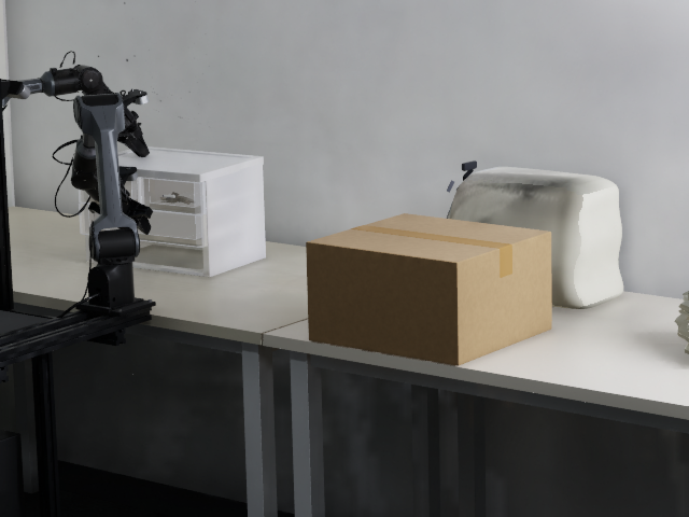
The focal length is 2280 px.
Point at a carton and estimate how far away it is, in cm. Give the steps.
Position in the image: (496, 298)
Edges: (307, 274), (552, 304)
Size in pixels = sqrt((552 - 307)^2 + (304 - 274)^2) = 247 px
Real size: about 49.1 cm
Depth = focal length * real size / size in pixels = 2280 * 49.1 / 247 = 453.2 cm
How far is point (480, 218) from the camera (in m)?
4.793
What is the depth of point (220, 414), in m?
5.632
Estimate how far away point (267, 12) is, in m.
5.301
